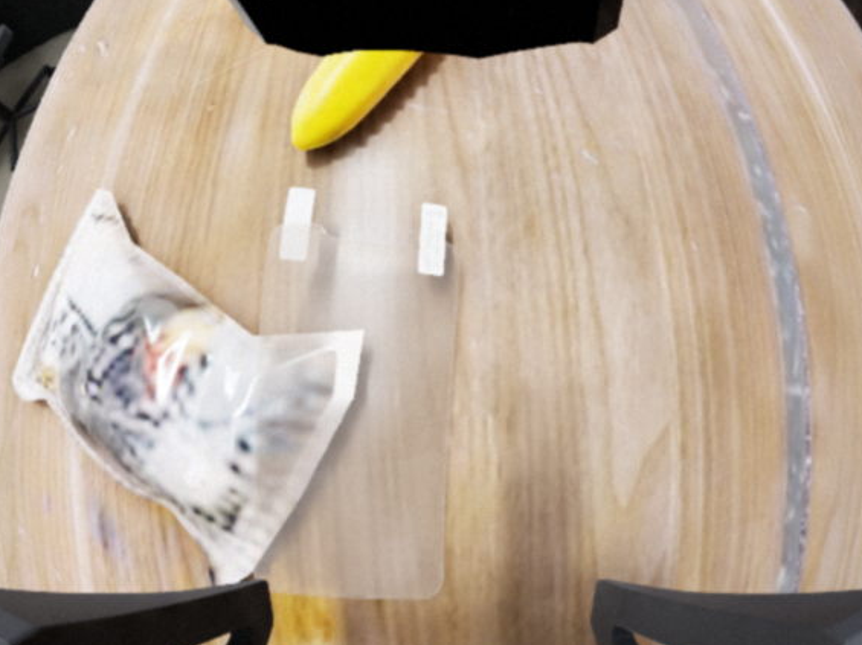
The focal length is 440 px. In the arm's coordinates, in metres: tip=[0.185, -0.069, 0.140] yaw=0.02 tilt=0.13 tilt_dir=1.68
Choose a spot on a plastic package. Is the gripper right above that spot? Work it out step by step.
Plastic package: pixel (157, 404)
Going straight down, the gripper lands at: (434, 548)
Gap right in the picture ≈ -0.104 m
Gap up in the picture ≈ 0.052 m
Picture right, in the arm's axes = (cos(yaw), sin(yaw)) = (cos(0.02), sin(0.02)) = (1.000, 0.020)
Picture up, in the arm's axes = (-sin(yaw), cos(yaw)) = (-0.020, 1.000)
Move = gap right · picture right + gap up · picture up = -0.104 · (1.000, 0.020) + 0.052 · (-0.020, 1.000) = (-0.105, 0.050) m
New position = tip + move = (0.185, -0.069) + (-0.105, 0.050) = (0.080, -0.019) m
Distance to move = √((-0.105)² + 0.050²) = 0.116 m
Lined up (within 0.02 m)? 0.116 ≥ 0.02, so no
